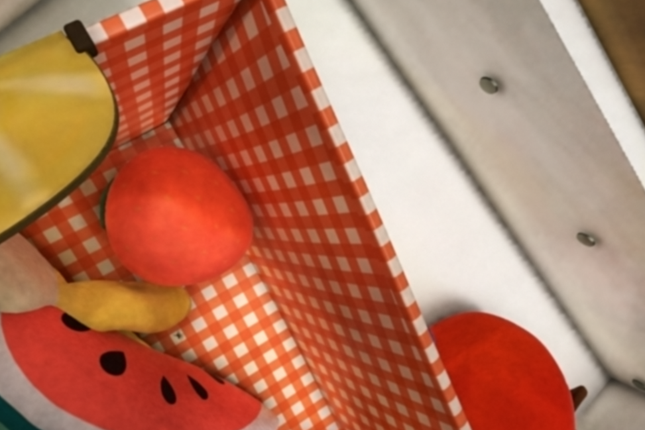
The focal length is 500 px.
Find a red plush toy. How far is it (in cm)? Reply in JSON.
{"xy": [162, 213], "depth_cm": 15.9}
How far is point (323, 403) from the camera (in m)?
0.252
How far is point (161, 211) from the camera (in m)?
0.159
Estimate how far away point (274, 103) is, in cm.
14.6
